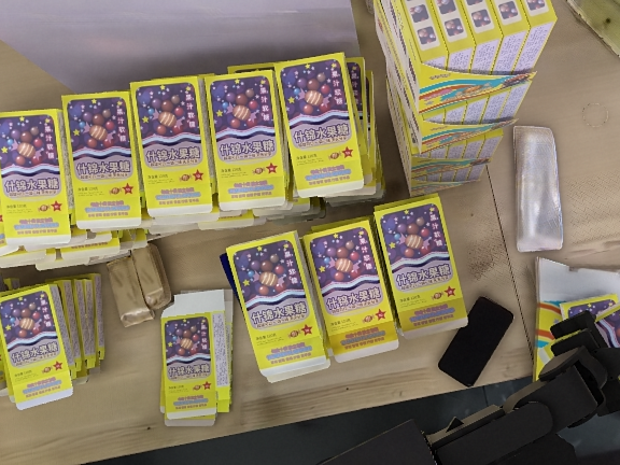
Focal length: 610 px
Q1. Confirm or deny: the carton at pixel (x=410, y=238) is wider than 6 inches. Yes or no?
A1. no

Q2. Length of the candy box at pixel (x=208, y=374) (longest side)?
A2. 9.2 inches

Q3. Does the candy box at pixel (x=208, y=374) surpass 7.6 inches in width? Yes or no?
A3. no

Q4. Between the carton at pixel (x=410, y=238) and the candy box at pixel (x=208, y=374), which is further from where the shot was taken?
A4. the candy box

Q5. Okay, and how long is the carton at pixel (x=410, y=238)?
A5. 7.5 inches

